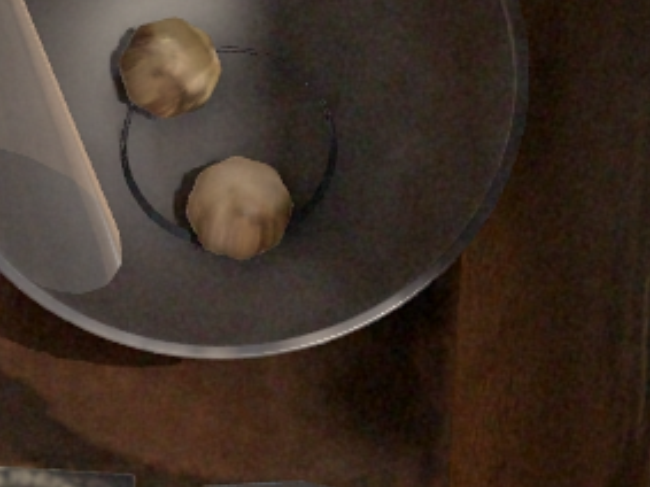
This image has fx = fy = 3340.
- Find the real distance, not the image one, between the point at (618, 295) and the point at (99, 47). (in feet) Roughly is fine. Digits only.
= 1
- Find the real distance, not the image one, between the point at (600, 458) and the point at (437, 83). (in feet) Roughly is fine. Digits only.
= 1
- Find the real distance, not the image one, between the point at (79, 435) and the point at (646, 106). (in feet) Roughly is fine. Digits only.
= 1
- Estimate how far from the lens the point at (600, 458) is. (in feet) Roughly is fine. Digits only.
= 5
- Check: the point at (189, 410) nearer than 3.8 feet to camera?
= No.
